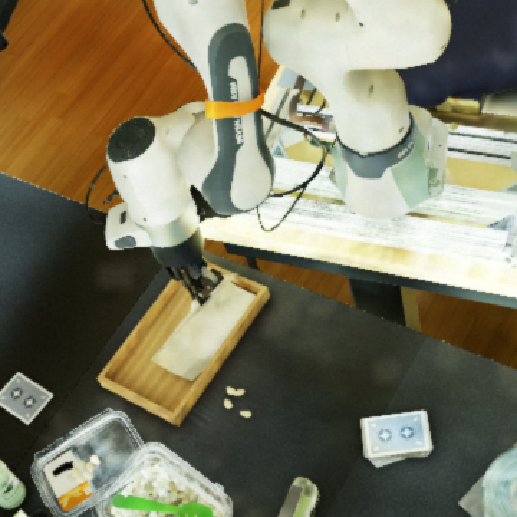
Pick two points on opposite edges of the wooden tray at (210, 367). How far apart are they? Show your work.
True size: about 25.9 cm
Edge pixels: (174, 419), (265, 291)
Size in the image = sqrt((265 - 174)^2 + (419 - 291)^2) = 157 px
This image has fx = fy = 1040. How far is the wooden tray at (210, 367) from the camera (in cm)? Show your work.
Depth = focal length * true size / size in the image = 1040 * 25.9 / 157 = 171.6 cm
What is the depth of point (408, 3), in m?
1.331
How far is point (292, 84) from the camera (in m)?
1.934
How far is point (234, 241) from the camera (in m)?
1.778
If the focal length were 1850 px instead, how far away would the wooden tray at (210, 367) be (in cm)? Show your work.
Depth = focal length * true size / size in the image = 1850 * 25.9 / 157 = 305.2 cm
